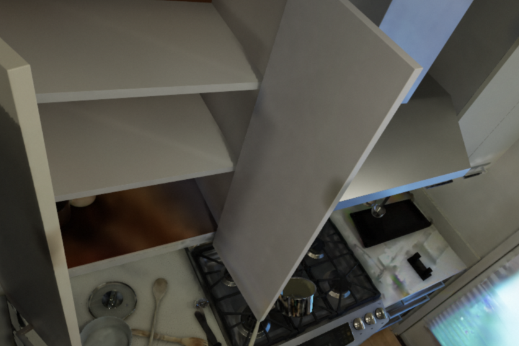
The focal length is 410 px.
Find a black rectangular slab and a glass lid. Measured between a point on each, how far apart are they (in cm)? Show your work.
Black rectangular slab: at (394, 227), depth: about 232.8 cm
Glass lid: at (121, 297), depth: about 159.4 cm
Gap in the image plane: about 128.2 cm
Depth gap = 232.8 - 159.4 = 73.4 cm
Distance = sqrt(gap in the image plane^2 + depth gap^2) = sqrt(128.2^2 + 73.4^2) = 147.7 cm
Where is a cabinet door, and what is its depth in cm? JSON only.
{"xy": [32, 276], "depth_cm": 68.5}
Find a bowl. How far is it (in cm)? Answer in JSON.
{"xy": [111, 338], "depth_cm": 151.4}
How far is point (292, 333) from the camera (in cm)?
170.1
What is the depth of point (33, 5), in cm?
79.4
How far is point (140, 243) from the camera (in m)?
1.173
